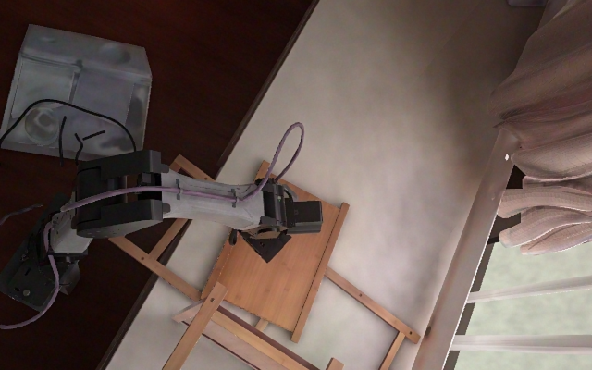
Which one is closer to the lens, the spot at pixel (445, 42) or the spot at pixel (296, 349), in this image?
A) the spot at pixel (296, 349)
B) the spot at pixel (445, 42)
Answer:
A) the spot at pixel (296, 349)
Compared with the spot at pixel (398, 149), is the spot at pixel (82, 216) closer to the camera?
A) No
B) Yes
Answer:
B) Yes
Next, the distance between the pale flat square panel @ (34, 87) and the spot at pixel (339, 153).
A) 2.9 feet
B) 1.0 feet
C) 1.7 feet
Answer:
A) 2.9 feet
Need depth of the pale flat square panel @ (34, 87) from the camera.
A) 8.5 feet
B) 5.2 feet
Answer:
B) 5.2 feet
What is the distance between the camera and the spot at pixel (402, 314)?
A) 4.2 feet
B) 15.5 feet
C) 29.7 feet
D) 8.1 feet
Answer:
A) 4.2 feet
Distance from the spot at pixel (445, 42) to the spot at pixel (398, 149)?
A) 1.2 feet
B) 2.6 feet
C) 1.8 feet
D) 0.8 feet
Answer:
A) 1.2 feet
How far away from the viewer does the spot at pixel (80, 69) sit?
A) 5.4 feet
B) 10.3 feet
C) 19.9 feet
Answer:
A) 5.4 feet
